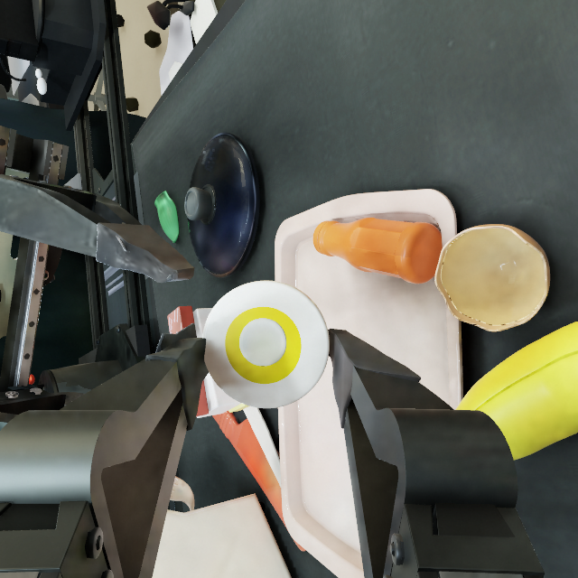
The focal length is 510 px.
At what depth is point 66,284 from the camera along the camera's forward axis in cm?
77.9

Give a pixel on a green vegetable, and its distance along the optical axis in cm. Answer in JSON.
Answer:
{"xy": [166, 209], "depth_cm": 52.1}

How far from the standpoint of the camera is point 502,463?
0.088 m

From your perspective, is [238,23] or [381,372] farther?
[238,23]

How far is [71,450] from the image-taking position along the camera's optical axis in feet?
0.293

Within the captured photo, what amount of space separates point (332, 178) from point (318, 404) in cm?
14.6

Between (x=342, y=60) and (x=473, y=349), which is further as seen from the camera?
(x=342, y=60)

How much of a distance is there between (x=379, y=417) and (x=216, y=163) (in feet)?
1.115

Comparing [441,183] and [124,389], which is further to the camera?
[441,183]

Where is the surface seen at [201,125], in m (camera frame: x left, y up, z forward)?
(0.080, 0.149, 0.468)

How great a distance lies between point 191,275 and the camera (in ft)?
0.597

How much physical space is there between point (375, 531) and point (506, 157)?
0.172 metres

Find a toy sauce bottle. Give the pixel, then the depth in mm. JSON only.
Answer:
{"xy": [400, 242], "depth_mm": 234}

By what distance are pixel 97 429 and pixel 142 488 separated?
0.137ft

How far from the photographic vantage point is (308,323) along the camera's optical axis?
6.04 inches

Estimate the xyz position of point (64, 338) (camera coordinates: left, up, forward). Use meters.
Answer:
(0.340, -0.075, 0.774)

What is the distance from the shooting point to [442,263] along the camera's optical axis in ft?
0.702

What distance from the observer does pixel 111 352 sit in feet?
1.992

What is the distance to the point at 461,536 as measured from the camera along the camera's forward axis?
0.083 m
